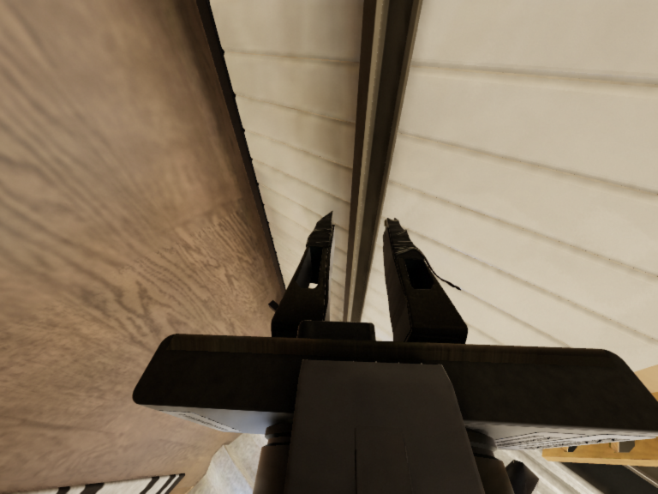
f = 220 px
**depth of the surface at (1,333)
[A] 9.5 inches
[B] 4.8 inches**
A

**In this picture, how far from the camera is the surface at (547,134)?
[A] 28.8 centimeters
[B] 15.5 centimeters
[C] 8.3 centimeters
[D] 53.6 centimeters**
C

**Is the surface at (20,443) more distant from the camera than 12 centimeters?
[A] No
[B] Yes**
B

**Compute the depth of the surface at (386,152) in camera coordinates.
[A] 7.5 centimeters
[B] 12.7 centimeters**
B

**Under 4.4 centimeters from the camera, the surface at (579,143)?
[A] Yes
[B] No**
B

